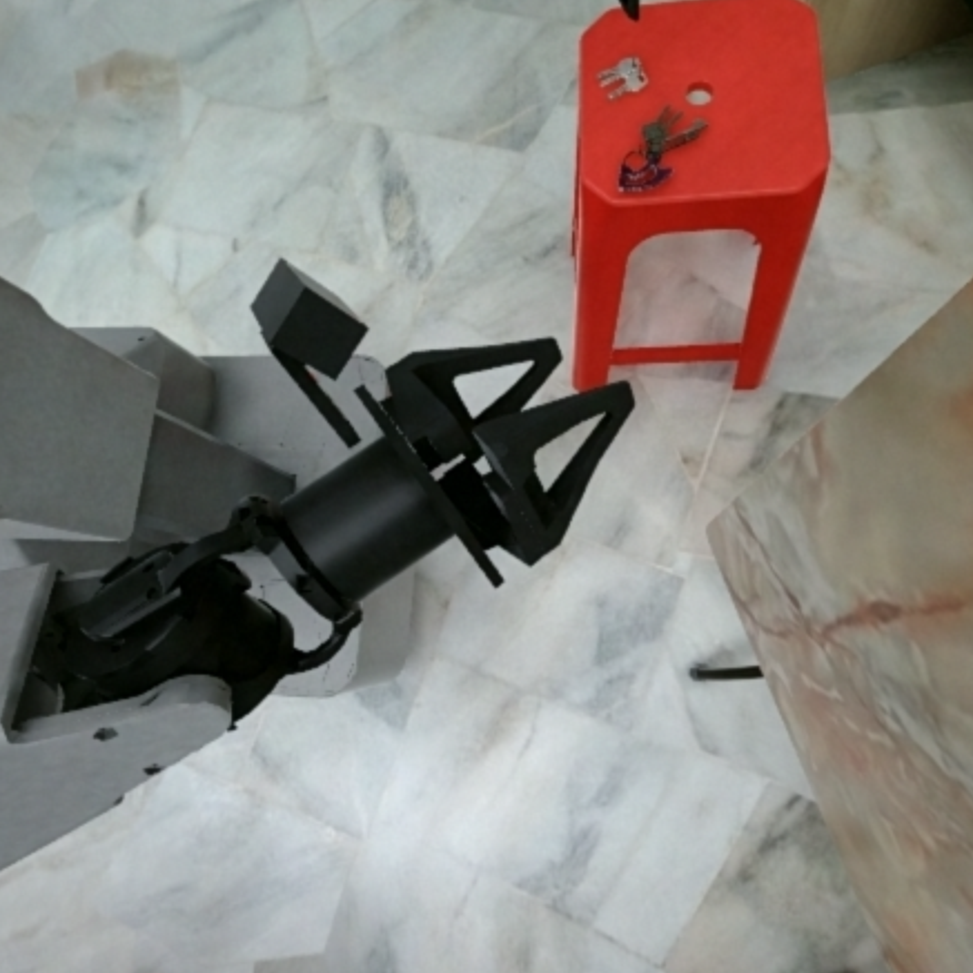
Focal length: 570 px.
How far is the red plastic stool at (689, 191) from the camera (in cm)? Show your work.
Actual size ≈ 28.1 cm
Edge pixels: (575, 191), (823, 191)
Size in the image = 823 - 575 = 248 px
Depth = focal length × actual size / size in the image = 570 × 28.1 / 248 = 64.6 cm
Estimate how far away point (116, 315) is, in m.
1.227
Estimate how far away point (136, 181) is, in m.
1.292
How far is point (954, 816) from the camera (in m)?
0.409
